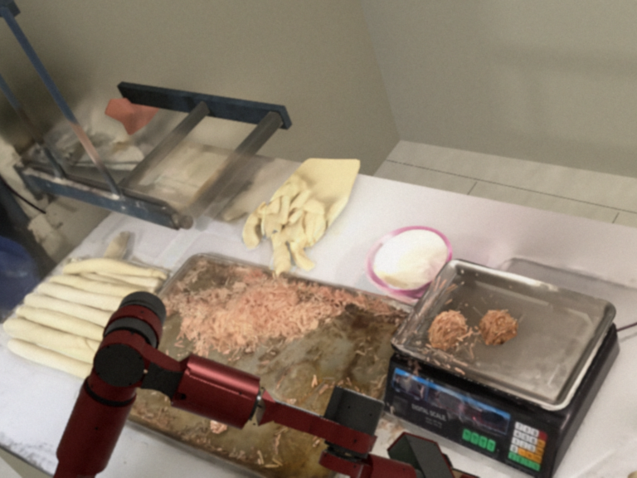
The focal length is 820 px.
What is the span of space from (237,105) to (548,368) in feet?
3.65

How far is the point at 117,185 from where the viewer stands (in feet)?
6.33

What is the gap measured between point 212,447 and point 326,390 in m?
0.24

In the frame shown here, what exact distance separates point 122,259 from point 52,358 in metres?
0.30

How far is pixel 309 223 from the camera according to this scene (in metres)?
1.90

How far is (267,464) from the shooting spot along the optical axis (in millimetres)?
1502

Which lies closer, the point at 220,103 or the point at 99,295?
the point at 99,295

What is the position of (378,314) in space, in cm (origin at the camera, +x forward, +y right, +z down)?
(167.7, 12.3, 15.3)

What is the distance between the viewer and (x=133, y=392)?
3.657 ft

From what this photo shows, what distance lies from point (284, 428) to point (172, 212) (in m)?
0.57

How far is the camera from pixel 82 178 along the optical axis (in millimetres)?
2045

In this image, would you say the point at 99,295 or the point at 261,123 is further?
the point at 261,123

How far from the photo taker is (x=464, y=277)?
1540 mm

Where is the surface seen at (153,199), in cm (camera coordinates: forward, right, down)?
(189.1, -37.4, -9.0)

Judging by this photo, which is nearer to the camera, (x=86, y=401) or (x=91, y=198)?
(x=86, y=401)

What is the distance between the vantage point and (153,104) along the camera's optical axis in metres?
2.33

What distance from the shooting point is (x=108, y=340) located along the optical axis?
1.02 metres

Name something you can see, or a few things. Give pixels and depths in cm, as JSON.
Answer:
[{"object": "dough stick", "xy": [65, 343], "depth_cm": 182.2}, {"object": "metal scale pan", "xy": [546, 364], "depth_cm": 134.9}]
